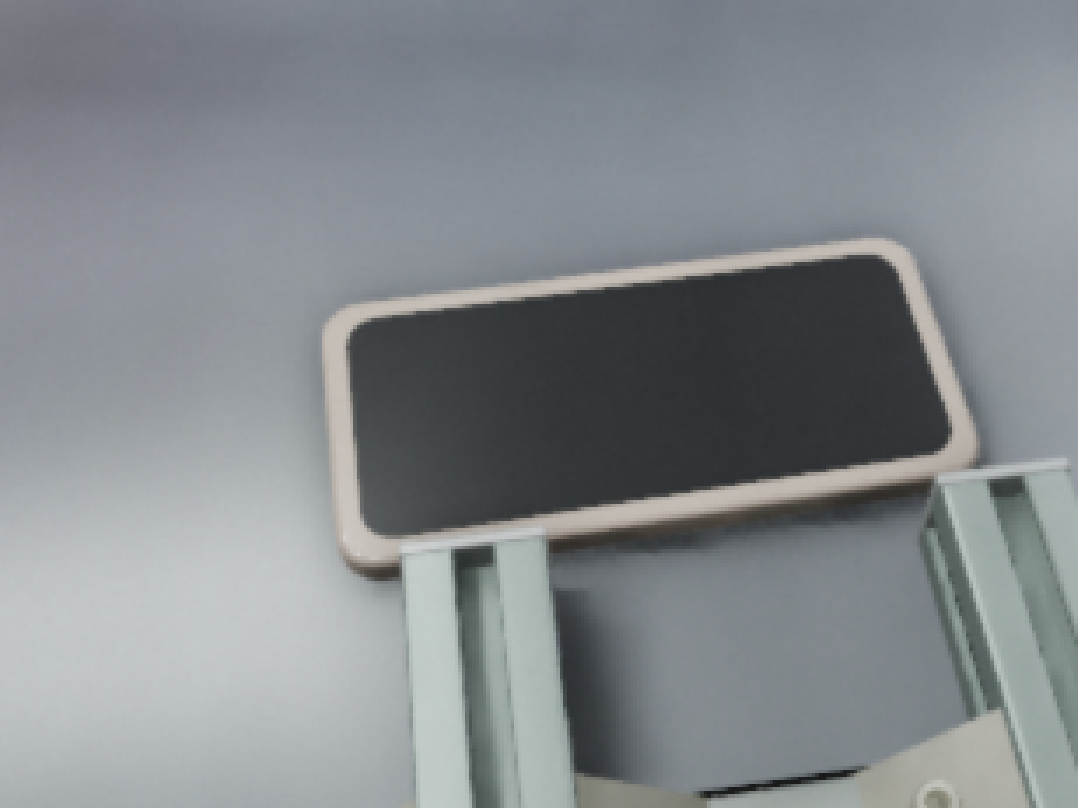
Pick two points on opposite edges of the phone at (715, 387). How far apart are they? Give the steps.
Real size ≈ 14.9 cm
Opposite edges: (329, 449), (948, 350)
Size in the image = √((948 − 329)² + (449 − 350)²) = 627 px
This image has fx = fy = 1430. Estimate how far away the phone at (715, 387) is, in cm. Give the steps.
Distance = focal length × real size / size in the image = 1430 × 14.9 / 627 = 34.0 cm
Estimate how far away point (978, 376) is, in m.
0.36
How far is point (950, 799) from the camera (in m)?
0.28
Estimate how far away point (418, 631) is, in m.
0.28
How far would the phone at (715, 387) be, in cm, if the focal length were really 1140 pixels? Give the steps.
Distance = focal length × real size / size in the image = 1140 × 14.9 / 627 = 27.1 cm
